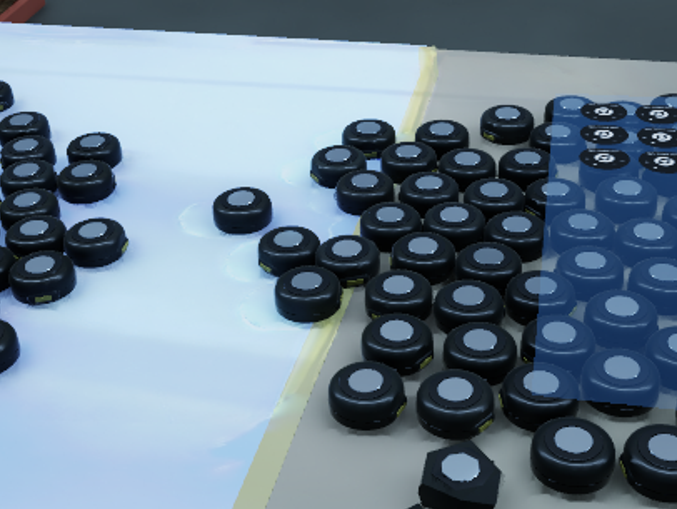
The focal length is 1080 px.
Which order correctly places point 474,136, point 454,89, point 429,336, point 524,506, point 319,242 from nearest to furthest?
point 524,506
point 429,336
point 319,242
point 474,136
point 454,89

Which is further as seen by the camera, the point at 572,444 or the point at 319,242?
the point at 319,242

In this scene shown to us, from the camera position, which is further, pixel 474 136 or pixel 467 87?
pixel 467 87

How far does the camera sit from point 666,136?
1.829 ft

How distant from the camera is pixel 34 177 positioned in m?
0.56

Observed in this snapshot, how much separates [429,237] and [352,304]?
0.05m

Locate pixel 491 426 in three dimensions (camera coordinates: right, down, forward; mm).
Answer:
(58, 65, 410)

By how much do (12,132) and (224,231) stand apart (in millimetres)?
160

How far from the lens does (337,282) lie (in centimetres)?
47.2

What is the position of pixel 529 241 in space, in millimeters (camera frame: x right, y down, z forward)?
(87, -6, 491)

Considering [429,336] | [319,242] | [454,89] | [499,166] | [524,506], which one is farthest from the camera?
[454,89]

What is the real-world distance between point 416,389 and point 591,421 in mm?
68

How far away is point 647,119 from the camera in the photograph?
0.57m

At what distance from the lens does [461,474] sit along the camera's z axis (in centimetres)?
37.4

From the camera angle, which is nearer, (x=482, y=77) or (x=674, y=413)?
(x=674, y=413)

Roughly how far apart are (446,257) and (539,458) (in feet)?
0.41

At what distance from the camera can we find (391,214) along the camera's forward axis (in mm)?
512

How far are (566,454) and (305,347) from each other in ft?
0.41

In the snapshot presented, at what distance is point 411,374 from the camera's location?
43.5 cm

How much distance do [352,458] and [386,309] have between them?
0.257ft

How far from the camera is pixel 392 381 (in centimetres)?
41.5

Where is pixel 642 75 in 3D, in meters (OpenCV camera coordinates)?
(0.184, -0.108, 0.652)

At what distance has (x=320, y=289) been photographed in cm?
46.6
